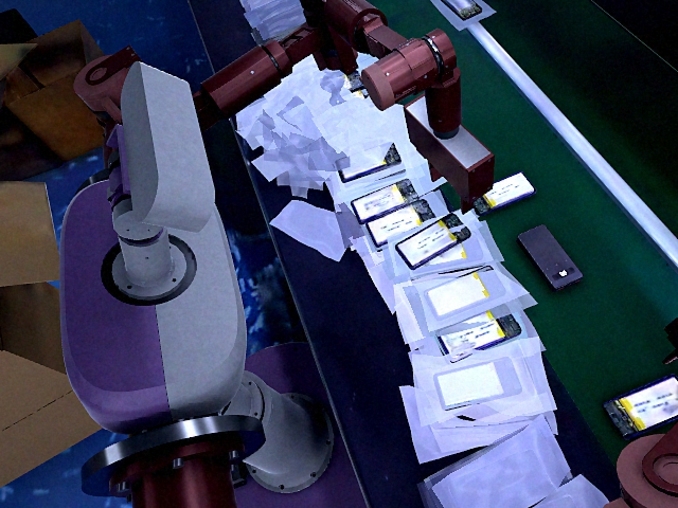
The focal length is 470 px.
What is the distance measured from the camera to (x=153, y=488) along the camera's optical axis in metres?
0.426

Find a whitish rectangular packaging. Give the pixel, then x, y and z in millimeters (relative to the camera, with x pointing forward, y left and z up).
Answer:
(541, 471), at (665, -285, -306)

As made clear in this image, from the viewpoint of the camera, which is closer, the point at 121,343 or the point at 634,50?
the point at 121,343

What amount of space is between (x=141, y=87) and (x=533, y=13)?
1325mm

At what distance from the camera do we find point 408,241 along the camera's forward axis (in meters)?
0.926

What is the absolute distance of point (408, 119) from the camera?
734mm

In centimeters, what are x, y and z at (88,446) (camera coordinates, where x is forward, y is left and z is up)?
(169.5, 89.7, -68.8)

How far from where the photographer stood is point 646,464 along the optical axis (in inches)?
11.91

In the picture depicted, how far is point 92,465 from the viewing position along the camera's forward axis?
0.416m

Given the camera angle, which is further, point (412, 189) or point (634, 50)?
point (634, 50)

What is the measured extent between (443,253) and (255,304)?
109.5 cm

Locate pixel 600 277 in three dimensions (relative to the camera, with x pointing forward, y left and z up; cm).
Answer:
(93.6, -51.6, -4.7)

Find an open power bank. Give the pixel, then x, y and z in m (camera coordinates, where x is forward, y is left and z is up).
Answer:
(409,249), at (0.918, -0.137, 0.009)

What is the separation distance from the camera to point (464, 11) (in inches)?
53.57

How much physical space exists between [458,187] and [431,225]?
0.739ft

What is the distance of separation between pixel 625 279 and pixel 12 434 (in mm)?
1740

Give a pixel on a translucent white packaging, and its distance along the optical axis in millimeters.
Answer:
[435, 296], 876 millimeters

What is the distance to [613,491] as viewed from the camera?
75.5 centimetres

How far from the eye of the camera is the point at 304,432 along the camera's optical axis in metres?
1.132

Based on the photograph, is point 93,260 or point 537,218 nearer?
point 93,260
